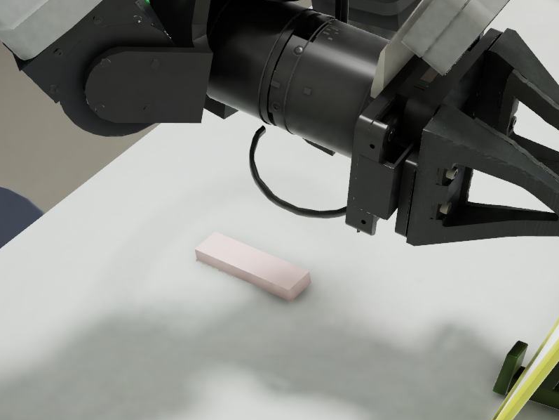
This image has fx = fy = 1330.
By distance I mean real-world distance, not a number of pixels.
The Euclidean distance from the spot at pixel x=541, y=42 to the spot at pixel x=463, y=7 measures 47 centimetres.
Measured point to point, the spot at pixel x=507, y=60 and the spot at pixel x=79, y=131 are 183 centimetres apart.
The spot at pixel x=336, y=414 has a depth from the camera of 70 centimetres.
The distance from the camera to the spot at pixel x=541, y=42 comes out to 97 centimetres.
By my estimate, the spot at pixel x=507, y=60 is 59 centimetres from the camera.
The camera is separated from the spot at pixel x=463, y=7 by 52 centimetres.
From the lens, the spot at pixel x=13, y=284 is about 83 centimetres away.
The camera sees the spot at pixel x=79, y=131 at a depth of 235 centimetres.
